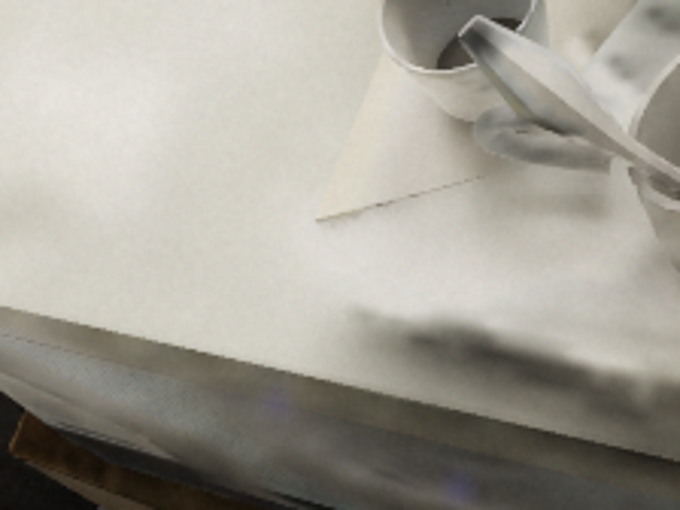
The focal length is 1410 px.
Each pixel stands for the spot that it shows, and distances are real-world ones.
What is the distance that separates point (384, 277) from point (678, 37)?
0.472ft

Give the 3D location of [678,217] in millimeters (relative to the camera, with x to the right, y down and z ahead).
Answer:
(107, -12, 453)

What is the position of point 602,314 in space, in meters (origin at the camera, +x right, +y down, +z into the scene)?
(0.093, 0.021, 0.508)

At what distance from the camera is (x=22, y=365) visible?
72.4 cm

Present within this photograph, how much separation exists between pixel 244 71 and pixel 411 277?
0.435 ft

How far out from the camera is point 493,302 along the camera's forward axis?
526 millimetres

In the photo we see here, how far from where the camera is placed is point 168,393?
26.07 inches

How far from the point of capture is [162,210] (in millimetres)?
602

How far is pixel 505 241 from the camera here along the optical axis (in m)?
0.534

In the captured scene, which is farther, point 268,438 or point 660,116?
point 268,438

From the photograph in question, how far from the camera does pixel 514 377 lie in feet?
1.680

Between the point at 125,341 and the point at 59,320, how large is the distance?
0.033m

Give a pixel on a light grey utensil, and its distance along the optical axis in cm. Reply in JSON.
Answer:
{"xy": [526, 71], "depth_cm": 43.6}

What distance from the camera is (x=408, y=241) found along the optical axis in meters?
0.550

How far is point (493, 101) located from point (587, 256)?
0.067 m

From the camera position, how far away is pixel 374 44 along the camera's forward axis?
0.592 metres
